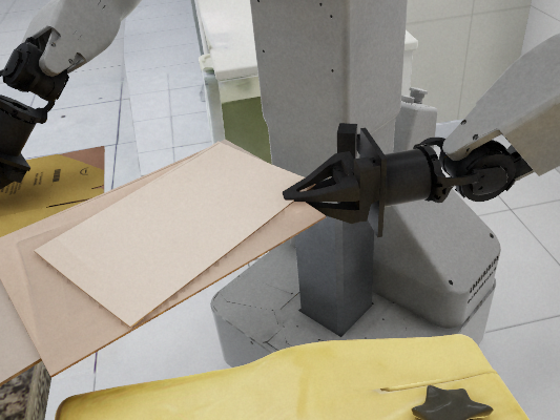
distance camera point (430, 173)
Estimated at 56.0 centimetres.
I want the one farther from the camera, point (244, 128) or the beige cardboard sheet @ (159, 235).
Point (244, 128) is farther.
is point (534, 350) further away than 210 centimetres from cam
Reply YES or NO.
NO.
Give the depth of the brown cardboard sheet @ (67, 309) relative to the camera.
The brown cardboard sheet @ (67, 309) sits about 46.8 centimetres away.
Point (414, 333) vs point (530, 46): is the first one farther from the camera? Reply YES or NO.
NO.
In terms of distance to the camera, which is greater: point (229, 212) or point (138, 317)?
Point (229, 212) is farther.
What's the as-the-crow-flies distance from the beige cardboard sheet @ (159, 235) to the brown cardboard sheet @ (67, 309)?
About 11.0 centimetres.
